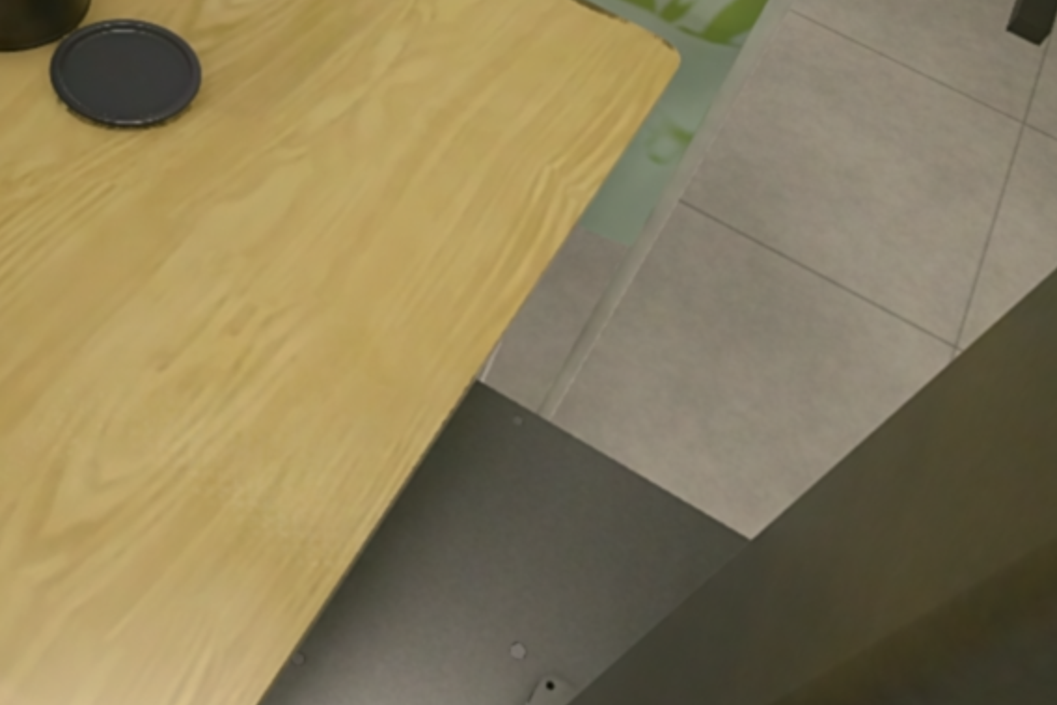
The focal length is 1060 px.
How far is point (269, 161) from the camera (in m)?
0.599
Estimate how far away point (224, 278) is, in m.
0.548
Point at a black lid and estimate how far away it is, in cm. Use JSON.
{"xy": [150, 69], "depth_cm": 62.0}
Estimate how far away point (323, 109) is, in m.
0.629
